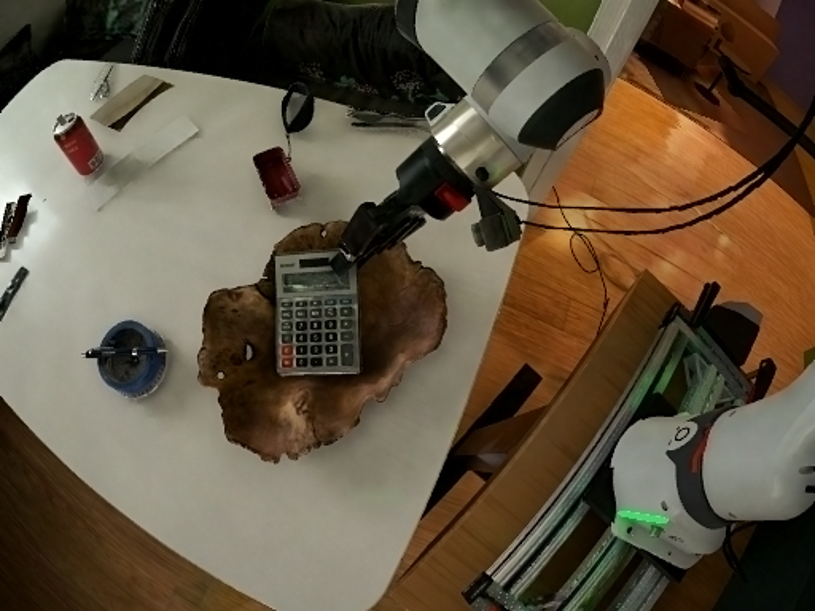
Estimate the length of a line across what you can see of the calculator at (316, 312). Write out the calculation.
Actual size ≈ 14.5 cm
Endpoints: (316, 250), (318, 375)
Size in the image = √((318 − 316)² + (375 − 250)²) = 125 px
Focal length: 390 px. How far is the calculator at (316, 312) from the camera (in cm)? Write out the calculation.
Distance = focal length × actual size ÷ size in the image = 390 × 14.5 ÷ 125 = 45.2 cm
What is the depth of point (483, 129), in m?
0.319
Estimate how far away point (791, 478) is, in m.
0.169
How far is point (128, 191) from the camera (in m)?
0.550
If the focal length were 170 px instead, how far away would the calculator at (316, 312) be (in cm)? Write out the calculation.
Distance = focal length × actual size ÷ size in the image = 170 × 14.5 ÷ 125 = 19.7 cm
